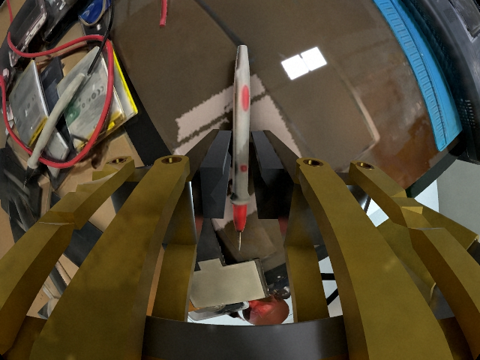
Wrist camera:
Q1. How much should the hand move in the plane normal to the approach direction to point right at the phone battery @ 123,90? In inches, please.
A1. It's 3.6 inches left and 1.7 inches up in the gripper's frame.

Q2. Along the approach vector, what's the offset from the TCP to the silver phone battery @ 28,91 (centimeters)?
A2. Roughly 1.3 centimeters ahead of the tips.

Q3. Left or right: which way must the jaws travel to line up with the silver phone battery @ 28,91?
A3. From what I can see, left.

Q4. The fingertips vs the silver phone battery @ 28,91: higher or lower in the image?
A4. In the image, the fingertips appear lower than the silver phone battery @ 28,91.

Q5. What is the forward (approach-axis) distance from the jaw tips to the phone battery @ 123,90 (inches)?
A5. About 0.8 inches.

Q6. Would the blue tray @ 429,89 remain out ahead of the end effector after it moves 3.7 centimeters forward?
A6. Nope.

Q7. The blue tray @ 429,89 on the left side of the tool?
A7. Nope.

